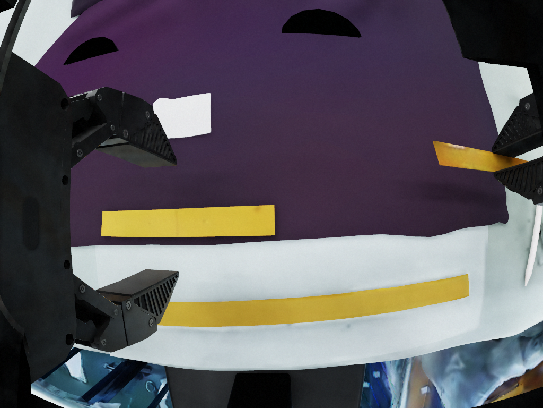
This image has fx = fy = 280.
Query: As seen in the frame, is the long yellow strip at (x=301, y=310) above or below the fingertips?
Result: below
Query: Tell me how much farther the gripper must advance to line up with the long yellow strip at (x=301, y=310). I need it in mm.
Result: 37mm
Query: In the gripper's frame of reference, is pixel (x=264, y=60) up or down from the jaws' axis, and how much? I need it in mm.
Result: up: 146mm
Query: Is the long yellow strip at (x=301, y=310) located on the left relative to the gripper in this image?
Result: no
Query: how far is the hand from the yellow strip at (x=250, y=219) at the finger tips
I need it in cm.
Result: 7.0cm
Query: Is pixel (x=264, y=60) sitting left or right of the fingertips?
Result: right
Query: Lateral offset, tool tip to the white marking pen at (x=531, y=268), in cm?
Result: right: 38.2cm
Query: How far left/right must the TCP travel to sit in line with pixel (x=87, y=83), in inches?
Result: left: 5.0in
